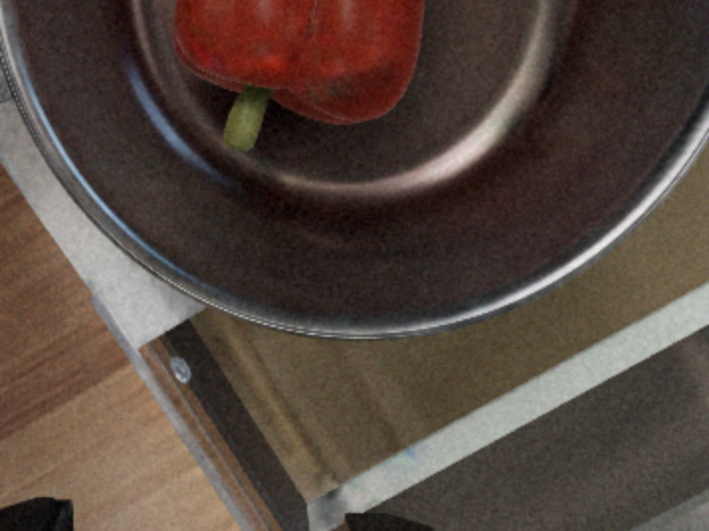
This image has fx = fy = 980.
(1) Report the depth value at the red bell pepper located at (319, 6). Give it in centimetres. Number only.
Solution: 15.7
(2) Tell me which of the surface at (389, 32) and the surface at (264, 470) is more distant from the lens.
Solution: surface at (264, 470)
(3) If I'm looking through this camera, how far away is the surface at (642, 391), in centimetres? Number only.
Solution: 79.9
(4) Taking depth into account, what's the distance between the surface at (389, 32) and the red bell pepper located at (319, 6), in centimetres? Number only.
Solution: 1.2
(5) Say how far the surface at (704, 310) is from the surface at (28, 248). Give it in centimetres. Number only.
Solution: 21.0
(6) Give me the direct distance from the surface at (264, 470) to the surface at (149, 250). Give it in centimetres. Number only.
Solution: 14.8
(7) Let me check the distance from the surface at (60, 440) to the surface at (642, 391). Give it in centimetres. Number only.
Solution: 64.1
(8) How far is the surface at (704, 310) from where the picture was taken, in centimetres? Number only.
Solution: 32.2
